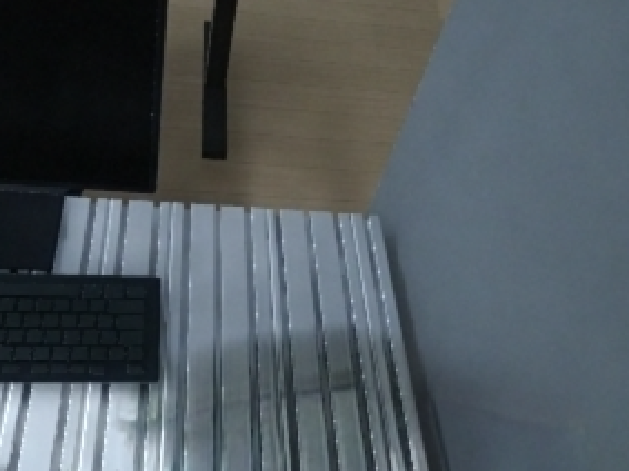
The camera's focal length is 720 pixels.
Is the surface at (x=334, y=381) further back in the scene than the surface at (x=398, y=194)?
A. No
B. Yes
A.
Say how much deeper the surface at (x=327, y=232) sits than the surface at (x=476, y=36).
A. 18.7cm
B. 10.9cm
A.
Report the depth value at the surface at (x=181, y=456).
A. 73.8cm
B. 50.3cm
A.
